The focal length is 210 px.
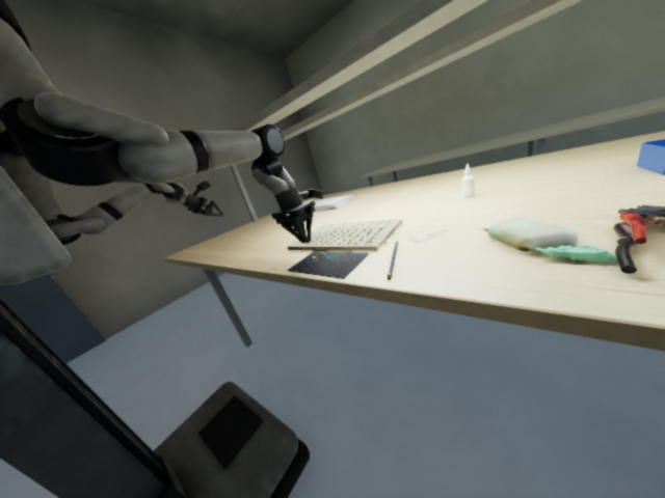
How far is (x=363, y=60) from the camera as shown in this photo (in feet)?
1.784

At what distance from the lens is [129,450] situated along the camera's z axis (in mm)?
513

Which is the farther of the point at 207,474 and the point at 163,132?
the point at 207,474

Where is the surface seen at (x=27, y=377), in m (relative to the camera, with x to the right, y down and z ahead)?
(-0.572, 0.241, 0.395)

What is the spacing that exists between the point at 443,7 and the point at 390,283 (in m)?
0.554

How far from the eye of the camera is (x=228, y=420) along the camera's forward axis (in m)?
0.769

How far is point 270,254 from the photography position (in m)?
0.687

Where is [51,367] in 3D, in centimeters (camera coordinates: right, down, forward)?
(-56.3, 23.8, 42.1)

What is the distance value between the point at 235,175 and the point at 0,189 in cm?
110.5

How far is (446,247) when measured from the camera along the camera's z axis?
1.388 feet

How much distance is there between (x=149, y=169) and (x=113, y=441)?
642 millimetres

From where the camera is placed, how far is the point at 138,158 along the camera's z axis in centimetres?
27.6

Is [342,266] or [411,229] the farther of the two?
[411,229]

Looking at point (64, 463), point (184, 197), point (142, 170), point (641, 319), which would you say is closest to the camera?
point (641, 319)

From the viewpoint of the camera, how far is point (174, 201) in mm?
809

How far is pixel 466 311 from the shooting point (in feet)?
0.932

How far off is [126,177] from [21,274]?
29.3cm
